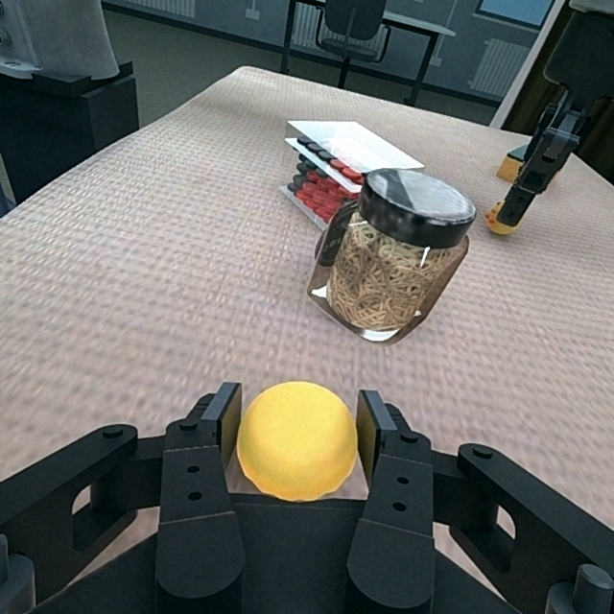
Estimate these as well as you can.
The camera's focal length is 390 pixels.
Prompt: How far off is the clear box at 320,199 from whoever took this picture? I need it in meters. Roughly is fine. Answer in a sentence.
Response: The estimated depth of the clear box at 320,199 from the camera is 0.34 m.

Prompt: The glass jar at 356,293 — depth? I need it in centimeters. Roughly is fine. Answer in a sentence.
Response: The range from the camera to the glass jar at 356,293 is 23 cm.

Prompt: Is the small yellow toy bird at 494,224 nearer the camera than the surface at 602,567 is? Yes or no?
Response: no

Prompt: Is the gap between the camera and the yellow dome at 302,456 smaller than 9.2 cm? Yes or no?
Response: no

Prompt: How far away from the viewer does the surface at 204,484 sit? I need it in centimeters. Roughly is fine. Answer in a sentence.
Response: Relative to the camera, the surface at 204,484 sits at a depth of 7 cm.

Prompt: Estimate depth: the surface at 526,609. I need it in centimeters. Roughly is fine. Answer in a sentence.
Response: The distance from the camera to the surface at 526,609 is 8 cm.

